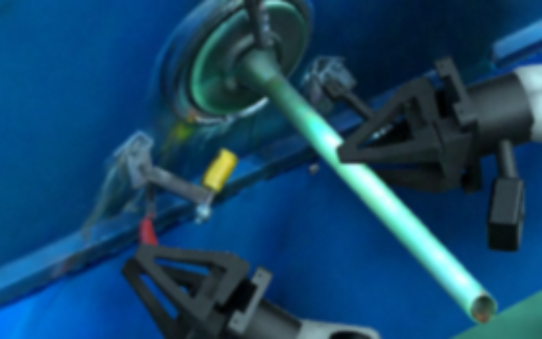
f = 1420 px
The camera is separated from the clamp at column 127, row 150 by 119.0 centimetres.
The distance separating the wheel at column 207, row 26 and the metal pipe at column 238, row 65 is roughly 5.1 centimetres.
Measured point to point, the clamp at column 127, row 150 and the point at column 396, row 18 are 28.3 centimetres apart.
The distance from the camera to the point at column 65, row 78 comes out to 109.5 centimetres.
